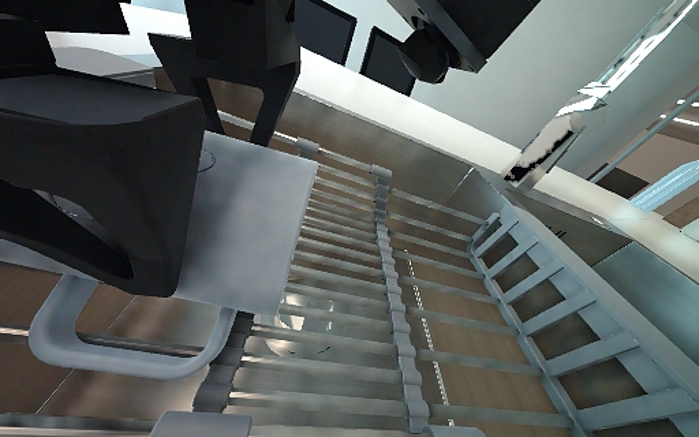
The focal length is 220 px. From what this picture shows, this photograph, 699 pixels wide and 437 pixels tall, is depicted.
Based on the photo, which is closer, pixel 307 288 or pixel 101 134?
pixel 101 134

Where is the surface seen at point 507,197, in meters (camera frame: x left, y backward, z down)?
(-0.204, -0.284, -0.027)

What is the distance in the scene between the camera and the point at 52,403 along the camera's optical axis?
0.167 meters

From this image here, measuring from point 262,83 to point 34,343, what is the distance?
0.134 m

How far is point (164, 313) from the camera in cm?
23.5

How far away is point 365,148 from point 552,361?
30.4cm

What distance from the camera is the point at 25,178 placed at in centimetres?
3.1

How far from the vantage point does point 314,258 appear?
17.0cm

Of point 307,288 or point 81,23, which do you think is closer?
point 81,23

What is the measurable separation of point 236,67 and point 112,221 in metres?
0.101

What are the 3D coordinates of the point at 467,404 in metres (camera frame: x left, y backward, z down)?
(-0.133, -0.246, 0.209)

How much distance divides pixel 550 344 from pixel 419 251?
0.239m

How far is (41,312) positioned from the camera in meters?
0.078

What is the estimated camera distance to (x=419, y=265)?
0.409 metres

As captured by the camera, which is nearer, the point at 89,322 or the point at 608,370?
the point at 608,370

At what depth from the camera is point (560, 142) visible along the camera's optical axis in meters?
0.300

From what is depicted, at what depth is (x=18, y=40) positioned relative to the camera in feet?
0.103

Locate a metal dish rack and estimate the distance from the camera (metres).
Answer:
(668, 366), 0.121 metres
